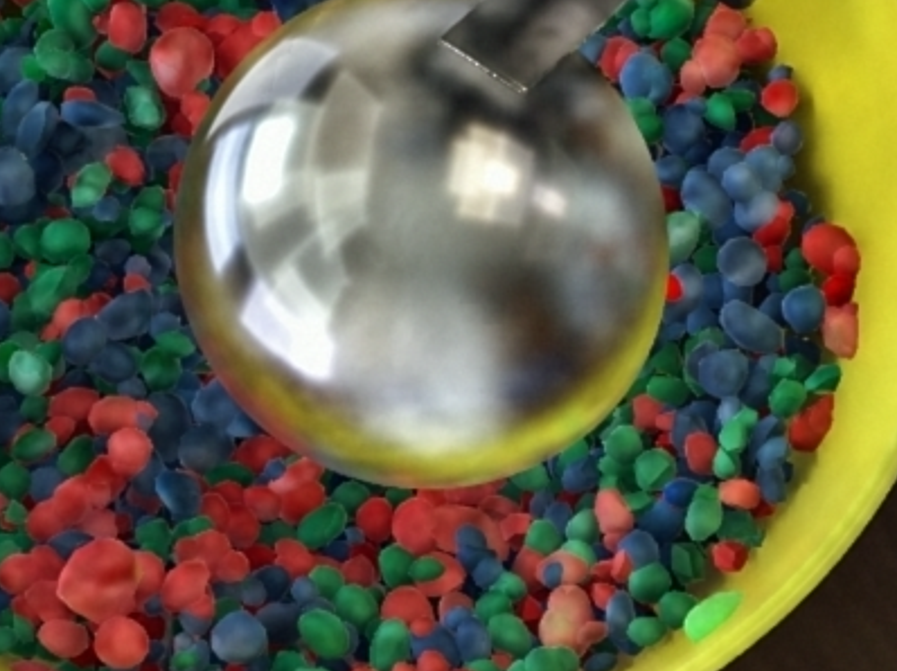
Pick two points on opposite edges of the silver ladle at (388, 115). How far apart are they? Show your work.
Actual span ≈ 5.3 cm
Edge pixels: (214, 97), (644, 142)
Span in the image = √((644 − 214)² + (142 − 97)²) = 432 px
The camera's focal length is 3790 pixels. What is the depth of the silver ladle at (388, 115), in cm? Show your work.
Depth = focal length × actual span ÷ span in the image = 3790 × 5.3 ÷ 432 = 46.5 cm
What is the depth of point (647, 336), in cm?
46.8
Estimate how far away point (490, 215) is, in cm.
44.9
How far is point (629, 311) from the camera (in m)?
0.462
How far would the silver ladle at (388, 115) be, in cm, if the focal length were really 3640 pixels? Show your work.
Depth = focal length × actual span ÷ span in the image = 3640 × 5.3 ÷ 432 = 44.7 cm
